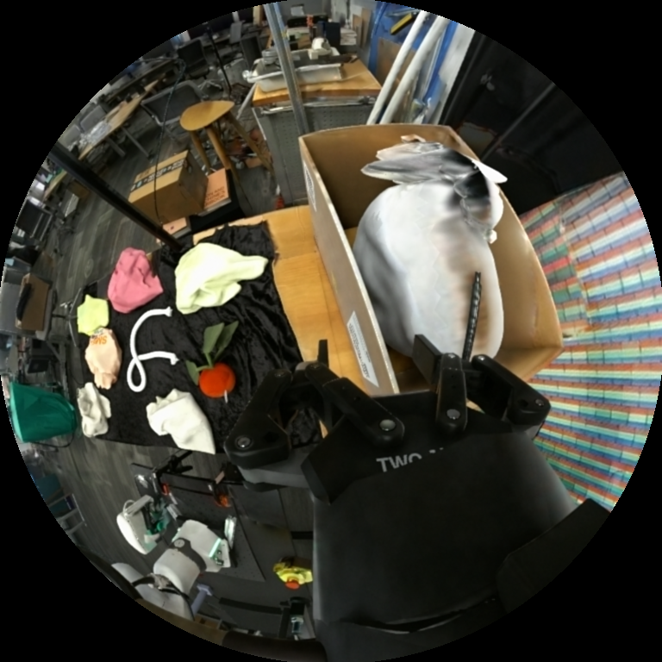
[INFO] d(the dark spiral rod seen at x=476, y=303, the long white tube seen at x=377, y=109): 0.921 meters
[INFO] d(the grey metal pole seen at x=293, y=96, the spot at pixel x=427, y=371): 0.919 meters
[INFO] d(the stool seen at x=216, y=110, the yellow cloth seen at x=95, y=313): 1.210 meters
[INFO] d(the spot at pixel x=427, y=173, the white towel seen at x=196, y=426): 0.633 meters
[INFO] d(the spot at pixel x=284, y=517, the pale green cloth seen at x=202, y=274): 0.698 meters
[INFO] d(the spot at pixel x=401, y=196, the spot at pixel x=498, y=244): 0.212 meters
[INFO] the spot at pixel x=427, y=173 depth estimate: 0.177 meters
